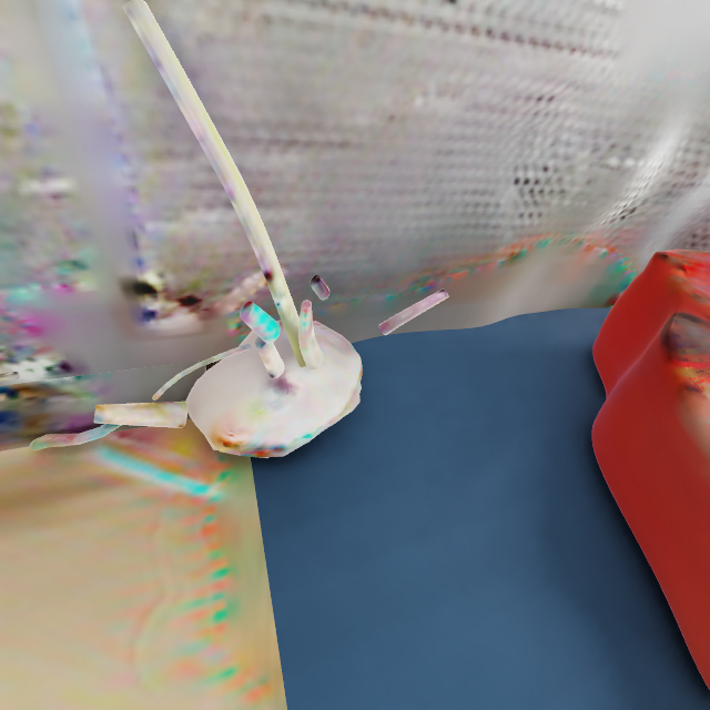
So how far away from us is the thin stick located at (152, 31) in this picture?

0.165 m

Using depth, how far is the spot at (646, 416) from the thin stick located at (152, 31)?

0.351 m

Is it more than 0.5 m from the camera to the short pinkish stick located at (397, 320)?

nope

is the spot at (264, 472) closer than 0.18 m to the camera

nope

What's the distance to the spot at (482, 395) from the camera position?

0.362 m

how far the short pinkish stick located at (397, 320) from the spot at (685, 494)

0.205 m

